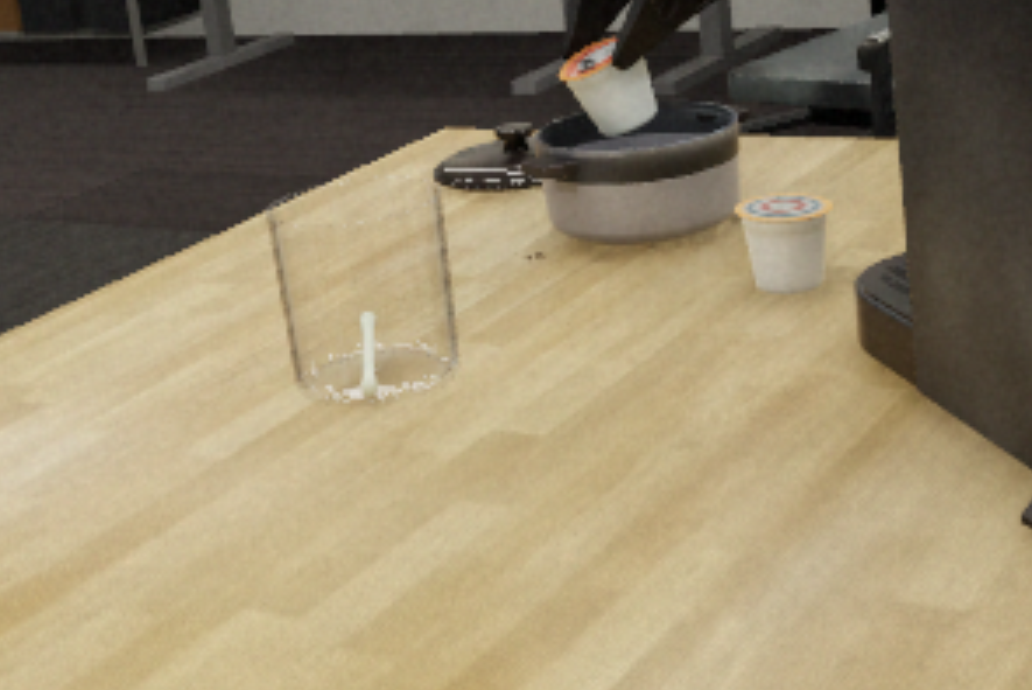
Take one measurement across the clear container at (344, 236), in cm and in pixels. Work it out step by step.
Actual size ≈ 8.4 cm
Edge pixels: (283, 305), (451, 277)
Apparent size = √((451 − 283)² + (305 − 277)²) = 170 px
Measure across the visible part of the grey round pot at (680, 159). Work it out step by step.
Actual size ≈ 13.1 cm
Edge pixels: (522, 173), (740, 173)
Apparent size = 740 − 522 = 218 px
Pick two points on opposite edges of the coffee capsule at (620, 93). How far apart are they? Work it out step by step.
Actual size ≈ 5.9 cm
Edge pixels: (586, 49), (643, 123)
Apparent size = √((643 − 586)² + (123 − 49)²) = 93 px
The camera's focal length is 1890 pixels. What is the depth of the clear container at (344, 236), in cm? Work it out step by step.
Distance = focal length × actual size ÷ apparent size = 1890 × 8.4 ÷ 170 = 93.4 cm
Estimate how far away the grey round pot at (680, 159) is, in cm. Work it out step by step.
Distance = focal length × actual size ÷ apparent size = 1890 × 13.1 ÷ 218 = 113.6 cm
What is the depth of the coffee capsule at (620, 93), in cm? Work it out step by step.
Distance = focal length × actual size ÷ apparent size = 1890 × 5.9 ÷ 93 = 119.9 cm
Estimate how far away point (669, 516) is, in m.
0.77
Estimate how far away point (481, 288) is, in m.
1.09
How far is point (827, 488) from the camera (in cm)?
77.0
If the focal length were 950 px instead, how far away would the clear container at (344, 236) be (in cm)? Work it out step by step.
Distance = focal length × actual size ÷ apparent size = 950 × 8.4 ÷ 170 = 46.9 cm
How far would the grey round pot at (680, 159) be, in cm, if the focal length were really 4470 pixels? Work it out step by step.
Distance = focal length × actual size ÷ apparent size = 4470 × 13.1 ÷ 218 = 268.6 cm
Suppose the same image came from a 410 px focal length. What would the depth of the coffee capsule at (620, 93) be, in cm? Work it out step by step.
Distance = focal length × actual size ÷ apparent size = 410 × 5.9 ÷ 93 = 26.0 cm
